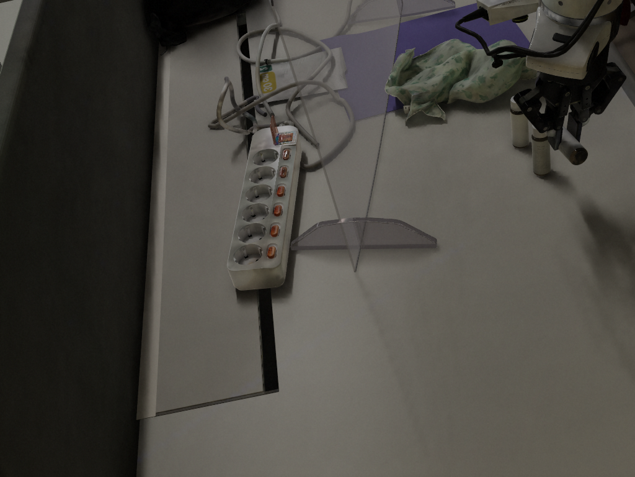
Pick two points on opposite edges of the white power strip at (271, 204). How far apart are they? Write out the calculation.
Actual span ≈ 7.7 cm
Endpoints: (239, 200), (294, 207)
Apparent span = sqrt((294 - 239)^2 + (207 - 200)^2) = 55 px
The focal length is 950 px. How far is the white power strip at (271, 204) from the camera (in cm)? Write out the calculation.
Depth = focal length * actual span / apparent span = 950 * 7.7 / 55 = 133.0 cm
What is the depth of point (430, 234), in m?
1.257
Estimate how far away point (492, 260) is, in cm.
119.9
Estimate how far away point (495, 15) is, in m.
1.084
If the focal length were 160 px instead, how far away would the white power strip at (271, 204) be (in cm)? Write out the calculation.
Depth = focal length * actual span / apparent span = 160 * 7.7 / 55 = 22.4 cm
